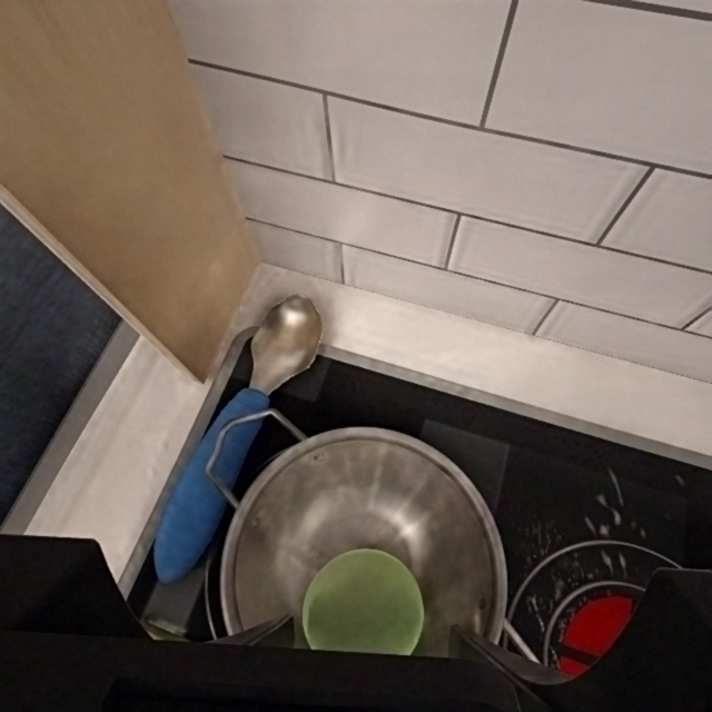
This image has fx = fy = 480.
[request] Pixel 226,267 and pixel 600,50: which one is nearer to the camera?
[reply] pixel 600,50
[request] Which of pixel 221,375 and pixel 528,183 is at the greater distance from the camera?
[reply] The more distant is pixel 221,375.
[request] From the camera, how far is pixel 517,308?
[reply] Roughly 218 millimetres from the viewpoint.
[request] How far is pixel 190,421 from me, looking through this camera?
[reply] Close to 222 millimetres.
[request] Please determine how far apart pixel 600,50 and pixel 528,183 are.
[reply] Best guess: 44 millimetres.
